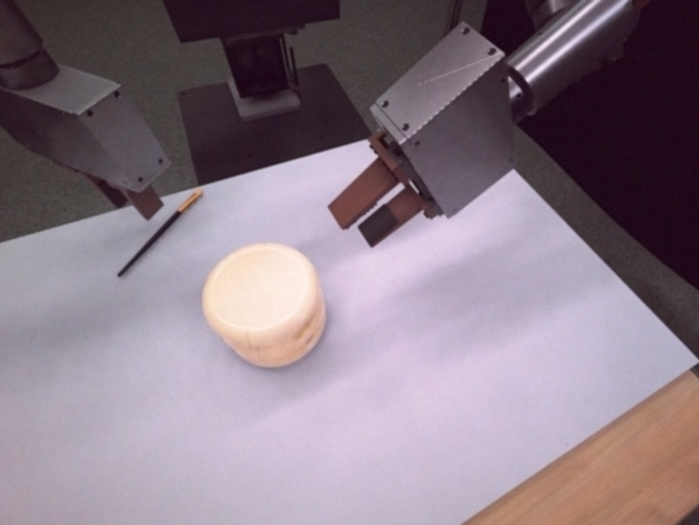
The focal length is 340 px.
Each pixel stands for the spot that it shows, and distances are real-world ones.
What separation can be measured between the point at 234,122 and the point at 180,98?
199 millimetres

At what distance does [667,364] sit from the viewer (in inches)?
13.85

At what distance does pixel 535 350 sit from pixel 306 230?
0.320 metres

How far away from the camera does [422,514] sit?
0.299 m

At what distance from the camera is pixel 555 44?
0.232 metres

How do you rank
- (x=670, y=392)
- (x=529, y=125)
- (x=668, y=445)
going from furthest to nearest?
(x=529, y=125) > (x=670, y=392) > (x=668, y=445)

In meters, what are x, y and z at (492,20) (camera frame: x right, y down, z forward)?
(0.623, -1.045, 1.408)

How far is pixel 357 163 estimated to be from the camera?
532mm

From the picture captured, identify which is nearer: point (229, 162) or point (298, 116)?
point (229, 162)

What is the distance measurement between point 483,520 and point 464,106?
0.360 metres

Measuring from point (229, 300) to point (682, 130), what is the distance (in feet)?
4.381

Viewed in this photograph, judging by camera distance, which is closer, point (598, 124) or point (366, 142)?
point (366, 142)

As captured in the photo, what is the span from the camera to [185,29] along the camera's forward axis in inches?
22.99

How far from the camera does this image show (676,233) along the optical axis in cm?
105.0

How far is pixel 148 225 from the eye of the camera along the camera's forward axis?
480mm

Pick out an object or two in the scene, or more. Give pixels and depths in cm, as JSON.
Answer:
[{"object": "cream ring shaped container", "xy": [253, 315], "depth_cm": 30.0}, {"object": "makeup brush", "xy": [180, 210], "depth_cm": 48.4}]

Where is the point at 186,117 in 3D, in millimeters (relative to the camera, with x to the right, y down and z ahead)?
(-447, -406, 995)

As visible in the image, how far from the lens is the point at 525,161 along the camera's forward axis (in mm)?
1424
